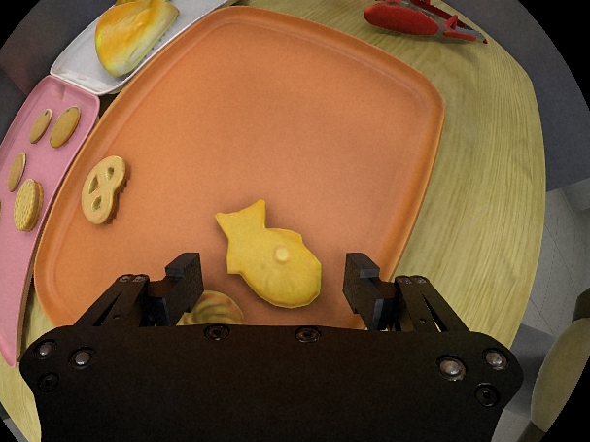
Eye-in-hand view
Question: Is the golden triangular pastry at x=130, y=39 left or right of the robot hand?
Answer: left

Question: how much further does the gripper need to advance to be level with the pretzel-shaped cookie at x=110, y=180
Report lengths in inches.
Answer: 1.5

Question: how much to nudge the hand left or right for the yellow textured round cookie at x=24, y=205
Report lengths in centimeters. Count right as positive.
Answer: -21.9

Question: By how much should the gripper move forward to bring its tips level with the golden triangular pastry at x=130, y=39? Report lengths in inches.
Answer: 2.7

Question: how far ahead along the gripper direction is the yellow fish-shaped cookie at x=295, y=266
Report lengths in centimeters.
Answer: 1.6

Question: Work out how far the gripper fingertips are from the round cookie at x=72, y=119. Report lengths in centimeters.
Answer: 21.6

